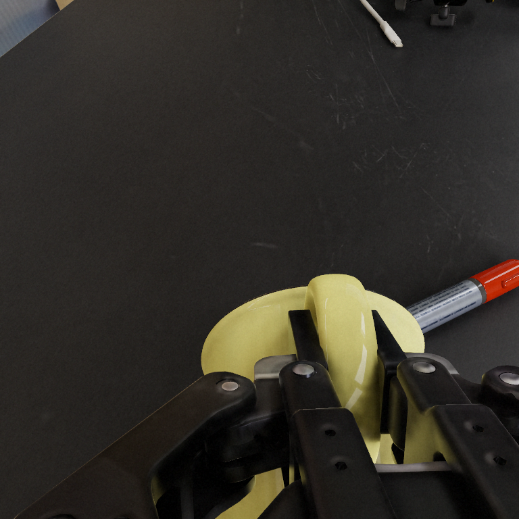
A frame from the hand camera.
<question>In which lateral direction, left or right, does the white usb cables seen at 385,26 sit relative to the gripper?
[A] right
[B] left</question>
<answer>[A] right</answer>
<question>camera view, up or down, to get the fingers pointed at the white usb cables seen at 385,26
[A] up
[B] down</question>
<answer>[A] up</answer>
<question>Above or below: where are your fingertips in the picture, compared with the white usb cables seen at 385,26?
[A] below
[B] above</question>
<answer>[A] below</answer>
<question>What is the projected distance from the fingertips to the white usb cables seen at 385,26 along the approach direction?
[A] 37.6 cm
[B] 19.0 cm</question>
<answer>[A] 37.6 cm</answer>
